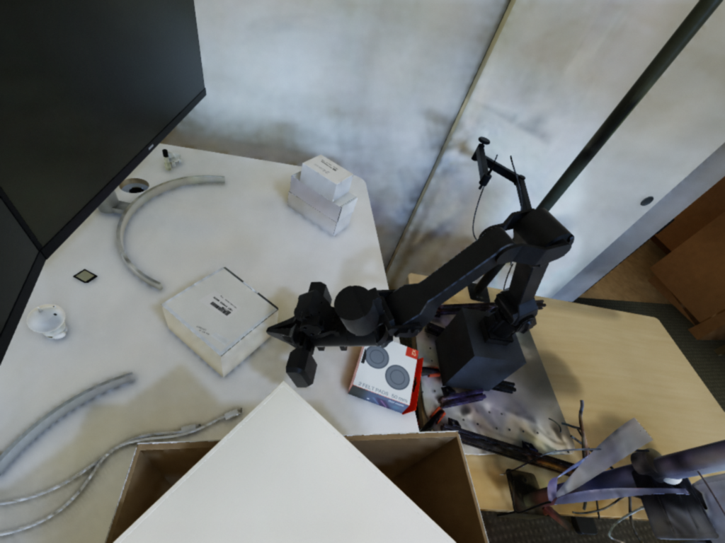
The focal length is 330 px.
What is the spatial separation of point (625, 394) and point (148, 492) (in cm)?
129.1

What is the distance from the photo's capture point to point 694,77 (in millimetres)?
1187

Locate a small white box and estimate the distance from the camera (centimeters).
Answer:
[318, 218], 90.5 centimeters

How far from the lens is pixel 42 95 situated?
0.401 meters

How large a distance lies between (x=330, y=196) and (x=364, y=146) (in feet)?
1.786

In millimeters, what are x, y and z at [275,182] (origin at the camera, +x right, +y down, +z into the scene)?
(-269, -278, 1011)

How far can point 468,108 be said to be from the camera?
3.849 feet

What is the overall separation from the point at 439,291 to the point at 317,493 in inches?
12.86

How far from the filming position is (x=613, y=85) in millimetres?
1173

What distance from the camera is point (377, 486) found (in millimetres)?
270

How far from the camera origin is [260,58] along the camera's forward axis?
1.019m

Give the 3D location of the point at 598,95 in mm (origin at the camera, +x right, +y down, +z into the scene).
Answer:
(864, -646, 1194)

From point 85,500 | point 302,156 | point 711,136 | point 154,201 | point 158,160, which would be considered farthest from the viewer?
point 711,136

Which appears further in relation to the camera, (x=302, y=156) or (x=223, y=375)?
(x=302, y=156)

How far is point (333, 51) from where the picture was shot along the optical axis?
1.030 m

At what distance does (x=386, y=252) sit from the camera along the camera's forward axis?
1.760 m

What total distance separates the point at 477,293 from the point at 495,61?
77.3cm
